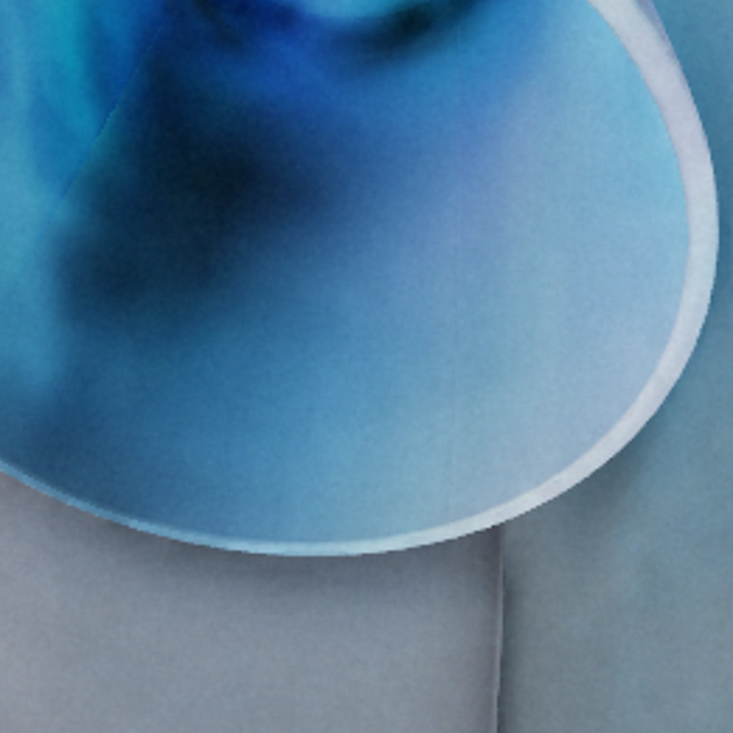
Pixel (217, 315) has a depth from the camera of 3.2 inches.
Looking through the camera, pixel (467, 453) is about 2.6 inches away.
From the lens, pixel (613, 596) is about 2.1 inches away.
